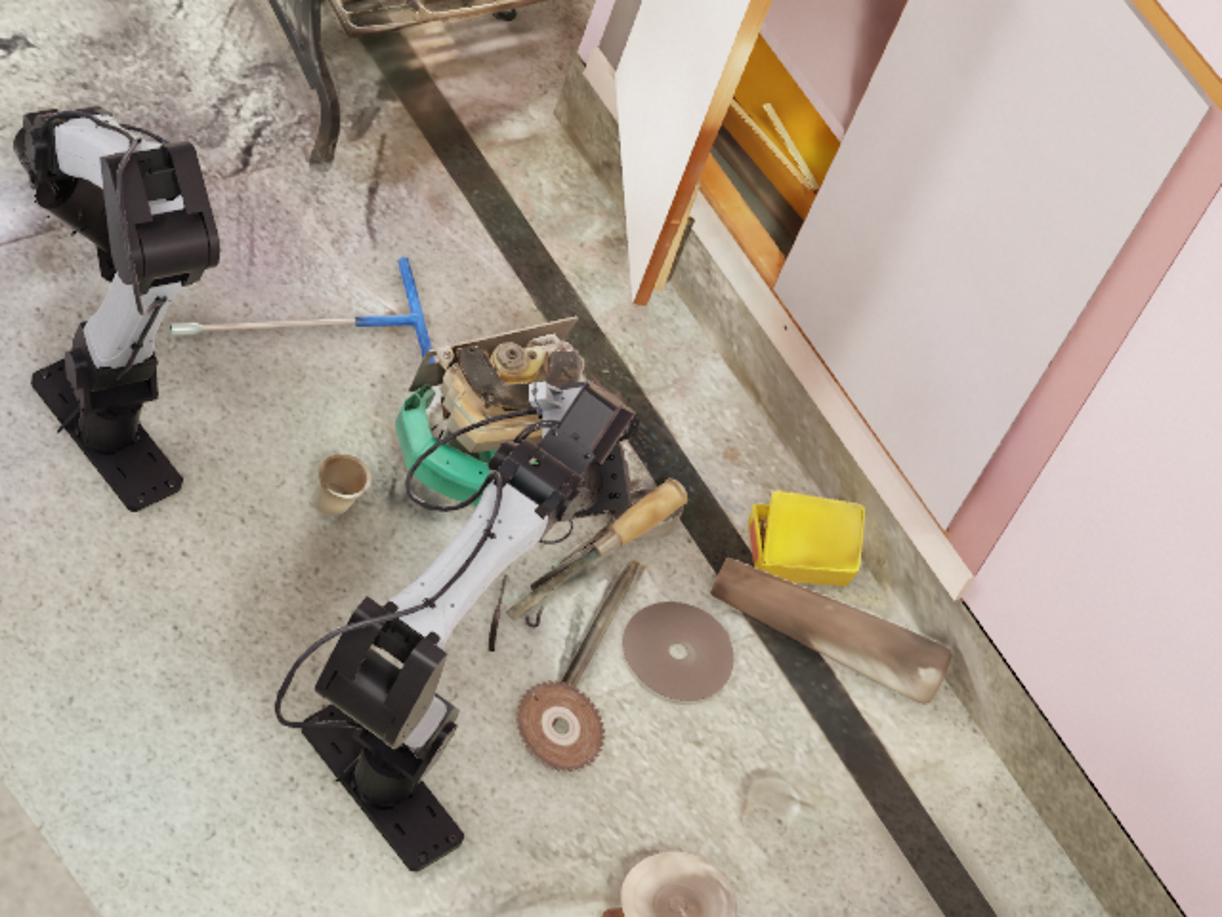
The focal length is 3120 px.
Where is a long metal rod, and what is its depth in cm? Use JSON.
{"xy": [573, 677], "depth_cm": 330.5}
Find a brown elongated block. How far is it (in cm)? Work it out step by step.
Pixel: (810, 612)
Edges: (718, 573), (942, 679)
Span in pixels = √((942 - 718)² + (679 - 573)²) = 248 px
Real span ≈ 26.8 cm
Distance from the camera = focal length · real span / span in pixels = 3120 · 26.8 / 248 = 337.2 cm
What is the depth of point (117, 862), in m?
3.060
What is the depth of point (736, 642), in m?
3.399
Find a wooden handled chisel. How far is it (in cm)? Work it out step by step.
Pixel: (657, 499)
Edges: (509, 616), (683, 486)
Span in pixels = √((683 - 509)² + (616 - 486)²) = 217 px
Real span ≈ 24.6 cm
Distance from the camera = focal length · real span / span in pixels = 3120 · 24.6 / 217 = 353.7 cm
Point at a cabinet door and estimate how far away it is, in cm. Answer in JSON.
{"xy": [976, 167], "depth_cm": 310.5}
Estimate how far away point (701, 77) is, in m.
3.204
